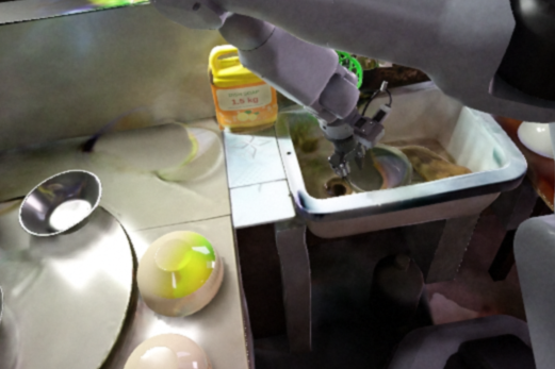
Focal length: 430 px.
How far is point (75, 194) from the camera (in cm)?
92.4
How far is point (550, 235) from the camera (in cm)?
60.4
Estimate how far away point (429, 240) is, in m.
1.362
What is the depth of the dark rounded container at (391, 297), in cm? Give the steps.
True size ≈ 14.4 cm
Opposite edges: (370, 285), (420, 293)
Size in the image = sqrt((420 - 370)^2 + (293 - 285)^2) = 51 px
Depth = focal length * true size / size in the image = 430 * 14.4 / 51 = 121.4 cm
